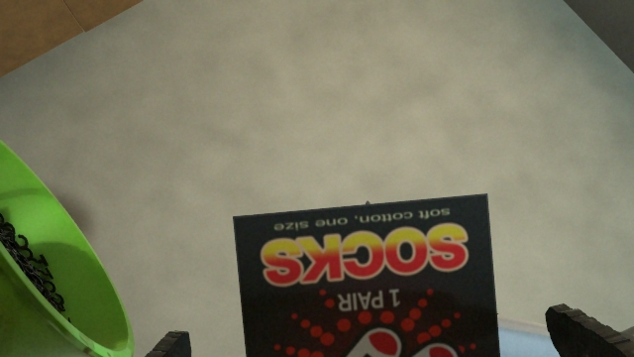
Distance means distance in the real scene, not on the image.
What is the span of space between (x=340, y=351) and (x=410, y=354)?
1.8 centimetres

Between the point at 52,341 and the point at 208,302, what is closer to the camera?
the point at 52,341

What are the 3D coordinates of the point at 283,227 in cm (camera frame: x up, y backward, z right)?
(-1.2, -13.3, -0.8)

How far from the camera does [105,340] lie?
2.159 feet

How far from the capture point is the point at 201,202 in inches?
80.72

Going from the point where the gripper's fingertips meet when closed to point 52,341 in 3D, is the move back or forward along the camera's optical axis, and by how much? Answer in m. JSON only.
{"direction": "forward", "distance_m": 0.380}

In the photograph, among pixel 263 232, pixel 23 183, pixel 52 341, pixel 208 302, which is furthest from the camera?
pixel 208 302

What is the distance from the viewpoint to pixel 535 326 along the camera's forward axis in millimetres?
445

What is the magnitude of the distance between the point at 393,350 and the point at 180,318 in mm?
1915

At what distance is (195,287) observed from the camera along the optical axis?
6.419 feet

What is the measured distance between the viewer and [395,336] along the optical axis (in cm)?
13.5

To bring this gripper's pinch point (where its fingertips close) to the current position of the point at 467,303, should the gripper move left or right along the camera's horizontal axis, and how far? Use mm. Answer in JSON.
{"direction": "right", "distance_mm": 26}

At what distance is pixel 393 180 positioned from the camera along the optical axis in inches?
83.09

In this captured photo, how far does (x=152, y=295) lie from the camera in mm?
1941

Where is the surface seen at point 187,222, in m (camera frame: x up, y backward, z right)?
(-0.168, -2.025, -0.492)

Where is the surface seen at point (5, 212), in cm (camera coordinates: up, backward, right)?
(-4.6, -71.3, -41.8)

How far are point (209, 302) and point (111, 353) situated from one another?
4.653 feet

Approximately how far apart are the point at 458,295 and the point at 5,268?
1.449 ft

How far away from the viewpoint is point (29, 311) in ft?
1.600

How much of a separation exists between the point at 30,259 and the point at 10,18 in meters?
1.367

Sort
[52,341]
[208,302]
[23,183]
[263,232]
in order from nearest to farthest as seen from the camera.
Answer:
1. [263,232]
2. [52,341]
3. [23,183]
4. [208,302]

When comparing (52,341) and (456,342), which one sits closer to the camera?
(456,342)

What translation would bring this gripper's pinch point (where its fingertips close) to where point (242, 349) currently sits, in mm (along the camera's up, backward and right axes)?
(-572, -1764, -279)

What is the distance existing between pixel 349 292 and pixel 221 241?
1.923m

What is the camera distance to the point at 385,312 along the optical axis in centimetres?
13.4

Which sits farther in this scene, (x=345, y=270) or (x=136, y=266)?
(x=136, y=266)

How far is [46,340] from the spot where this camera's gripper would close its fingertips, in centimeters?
48.1
